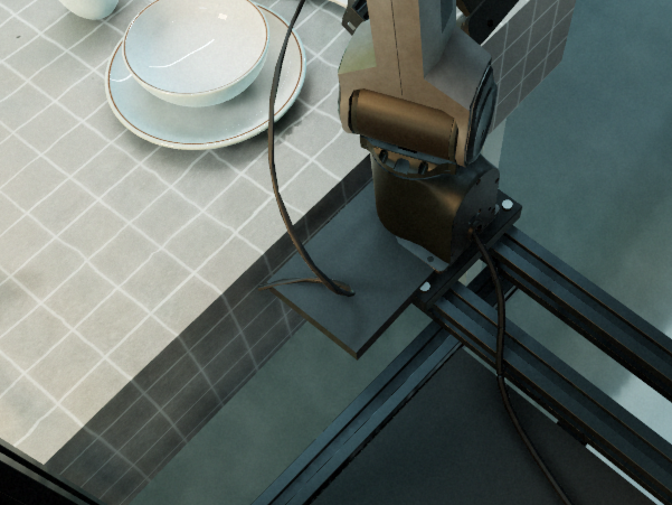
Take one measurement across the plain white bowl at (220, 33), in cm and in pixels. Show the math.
Actual size: about 12.6 cm
Opposite edges: (121, 47), (268, 47)
Size in the image = 268 - 121 = 147 px
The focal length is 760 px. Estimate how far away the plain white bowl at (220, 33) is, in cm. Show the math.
Distance = focal length * actual size / size in the image = 760 * 12.6 / 147 = 65.1 cm
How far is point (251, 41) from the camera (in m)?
0.689
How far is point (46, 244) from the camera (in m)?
0.631
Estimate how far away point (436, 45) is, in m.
0.439
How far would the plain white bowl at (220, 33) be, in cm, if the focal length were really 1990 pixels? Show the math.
Distance = focal length * actual size / size in the image = 1990 * 12.6 / 147 = 170.6 cm
